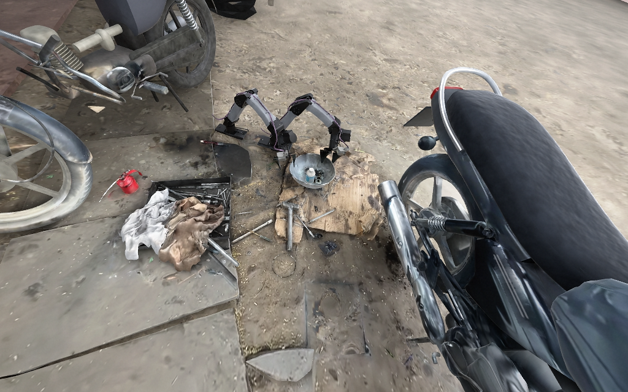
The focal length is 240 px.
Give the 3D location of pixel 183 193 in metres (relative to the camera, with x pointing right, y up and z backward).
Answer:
(-0.707, 0.012, -1.286)

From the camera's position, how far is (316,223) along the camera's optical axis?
1396 millimetres

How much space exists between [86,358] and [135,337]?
0.149 m

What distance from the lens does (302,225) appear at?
4.502 ft

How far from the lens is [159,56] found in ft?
4.474

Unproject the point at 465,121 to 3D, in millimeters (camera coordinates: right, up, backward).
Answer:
(475, 234, -745)

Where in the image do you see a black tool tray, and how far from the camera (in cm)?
[190,182], 132.9 cm

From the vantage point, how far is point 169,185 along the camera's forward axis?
131.5 cm

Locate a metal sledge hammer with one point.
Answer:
(292, 206)

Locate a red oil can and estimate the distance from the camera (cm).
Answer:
(129, 180), 122.0 cm

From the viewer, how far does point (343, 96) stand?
87.26 inches

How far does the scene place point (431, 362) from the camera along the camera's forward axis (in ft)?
3.516

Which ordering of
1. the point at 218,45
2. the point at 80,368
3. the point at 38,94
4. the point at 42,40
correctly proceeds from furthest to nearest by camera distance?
the point at 218,45 > the point at 38,94 > the point at 42,40 > the point at 80,368

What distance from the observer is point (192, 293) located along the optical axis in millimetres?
1021

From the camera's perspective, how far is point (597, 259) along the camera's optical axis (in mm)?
524

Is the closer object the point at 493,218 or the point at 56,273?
the point at 493,218

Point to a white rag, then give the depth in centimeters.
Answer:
[143, 227], 107.2 centimeters

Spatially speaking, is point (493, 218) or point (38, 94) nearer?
point (493, 218)

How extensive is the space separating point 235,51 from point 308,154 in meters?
1.602

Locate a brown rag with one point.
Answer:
[189, 233]

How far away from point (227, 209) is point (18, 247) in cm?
86.6

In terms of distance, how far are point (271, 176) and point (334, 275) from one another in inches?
29.19
